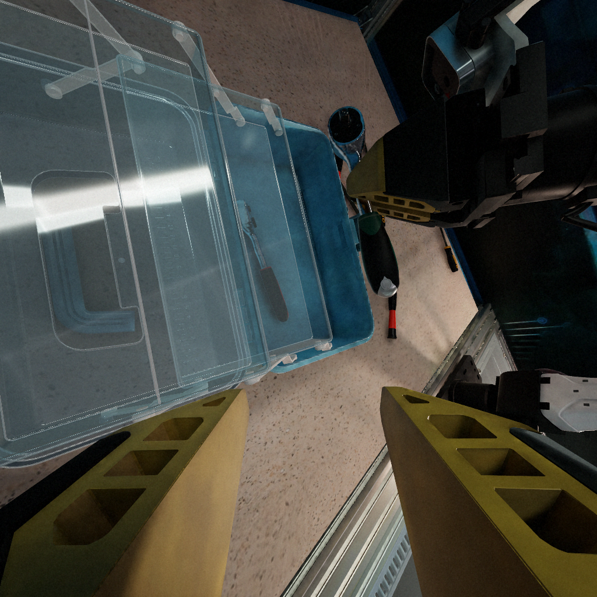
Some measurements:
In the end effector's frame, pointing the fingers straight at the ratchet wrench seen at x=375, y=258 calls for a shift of 4.5 cm right and 2.4 cm up.
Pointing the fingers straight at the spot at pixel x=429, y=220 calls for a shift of 8.9 cm right and 4.7 cm up.
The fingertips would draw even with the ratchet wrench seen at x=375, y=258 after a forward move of 10.9 cm.
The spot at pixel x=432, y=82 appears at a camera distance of 20.1 cm.
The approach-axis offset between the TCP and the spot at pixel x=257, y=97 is 37.7 cm.
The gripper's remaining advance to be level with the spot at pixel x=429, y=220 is 13.4 cm.
